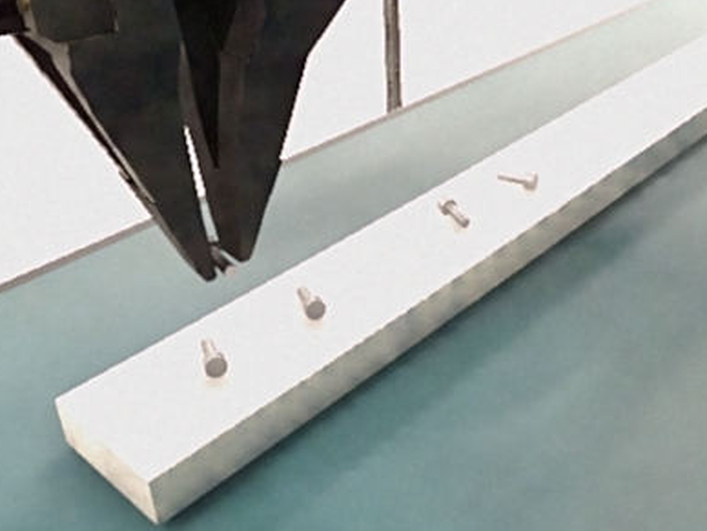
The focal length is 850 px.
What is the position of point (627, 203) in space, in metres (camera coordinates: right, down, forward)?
(0.108, -0.025, 0.338)

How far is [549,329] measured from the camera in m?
0.27

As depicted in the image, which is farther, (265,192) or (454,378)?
(454,378)

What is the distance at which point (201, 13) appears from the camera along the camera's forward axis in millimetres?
220

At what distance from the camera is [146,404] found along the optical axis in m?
0.23

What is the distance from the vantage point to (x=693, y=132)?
0.38 metres

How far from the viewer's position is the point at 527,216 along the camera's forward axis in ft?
0.99

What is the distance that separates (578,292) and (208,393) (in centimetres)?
13.1

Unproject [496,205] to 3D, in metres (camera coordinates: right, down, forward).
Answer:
(0.052, -0.022, 0.311)

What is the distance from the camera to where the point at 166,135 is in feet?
0.63

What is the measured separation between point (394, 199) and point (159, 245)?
0.10 metres

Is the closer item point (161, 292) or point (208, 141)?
point (208, 141)

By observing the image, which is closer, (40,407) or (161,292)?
(40,407)

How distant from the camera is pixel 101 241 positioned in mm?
336

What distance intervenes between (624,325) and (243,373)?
0.397 ft

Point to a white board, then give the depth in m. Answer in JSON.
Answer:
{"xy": [285, 376], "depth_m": 0.233}

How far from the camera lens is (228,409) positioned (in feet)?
0.73

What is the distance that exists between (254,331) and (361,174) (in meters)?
0.14
